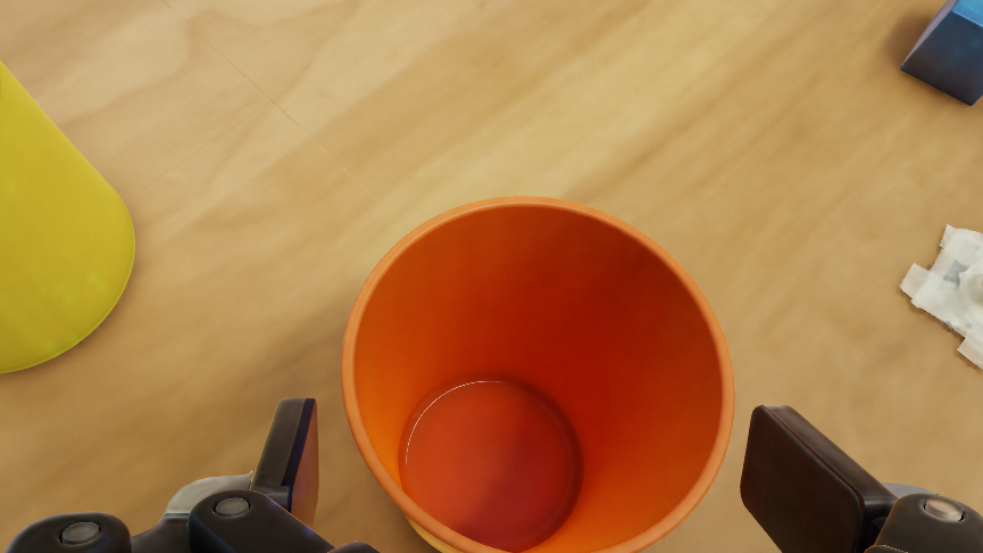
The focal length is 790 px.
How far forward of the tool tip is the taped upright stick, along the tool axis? about 8.5 centimeters
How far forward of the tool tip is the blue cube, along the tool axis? about 14.1 centimeters
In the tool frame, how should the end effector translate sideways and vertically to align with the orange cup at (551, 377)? right 1.7 centimeters, down 1.5 centimeters
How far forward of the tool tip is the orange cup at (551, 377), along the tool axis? about 5.6 centimeters
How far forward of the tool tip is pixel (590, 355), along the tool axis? about 3.8 centimeters
